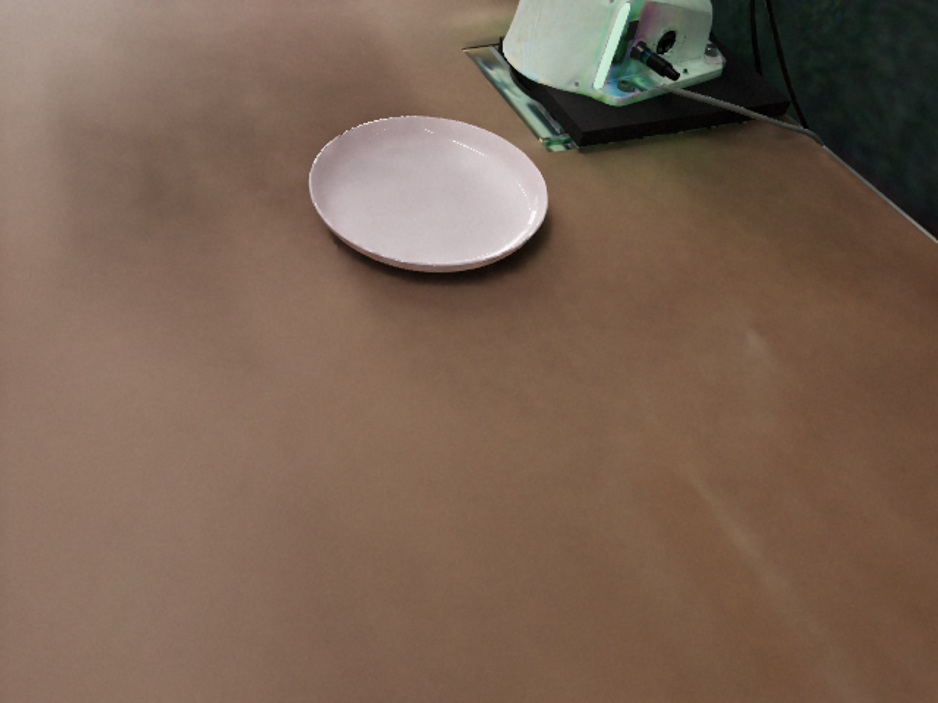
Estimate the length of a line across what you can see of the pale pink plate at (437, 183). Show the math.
Actual size ~ 18.5 cm
Opposite edges: (310, 194), (547, 194)
Apparent size = 547 - 310 = 237 px
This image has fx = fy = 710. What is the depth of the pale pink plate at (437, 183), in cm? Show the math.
Distance = focal length * actual size / apparent size = 710 * 18.5 / 237 = 55.4 cm
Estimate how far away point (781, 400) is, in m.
0.474
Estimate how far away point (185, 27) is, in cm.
70.1
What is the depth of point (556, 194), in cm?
59.4
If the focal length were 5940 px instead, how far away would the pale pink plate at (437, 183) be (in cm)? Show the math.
Distance = focal length * actual size / apparent size = 5940 * 18.5 / 237 = 463.7 cm
